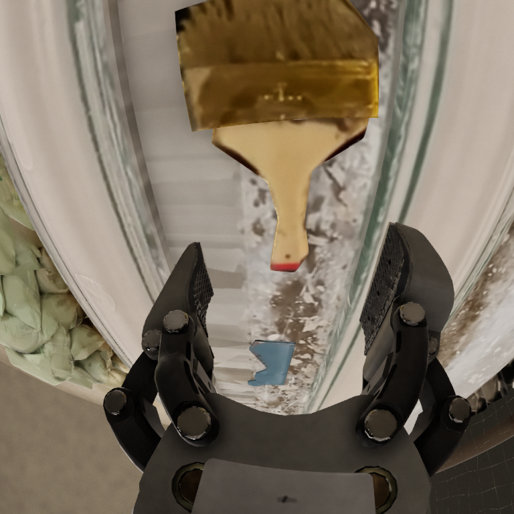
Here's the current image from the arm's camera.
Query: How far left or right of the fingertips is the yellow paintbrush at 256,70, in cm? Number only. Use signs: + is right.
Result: -1.9
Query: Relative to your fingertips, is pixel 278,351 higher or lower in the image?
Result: lower
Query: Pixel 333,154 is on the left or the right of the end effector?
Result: right
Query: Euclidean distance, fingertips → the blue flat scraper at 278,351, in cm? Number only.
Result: 21.4
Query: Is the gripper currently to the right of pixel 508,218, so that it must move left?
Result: no
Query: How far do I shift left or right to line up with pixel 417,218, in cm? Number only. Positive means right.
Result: 8.3
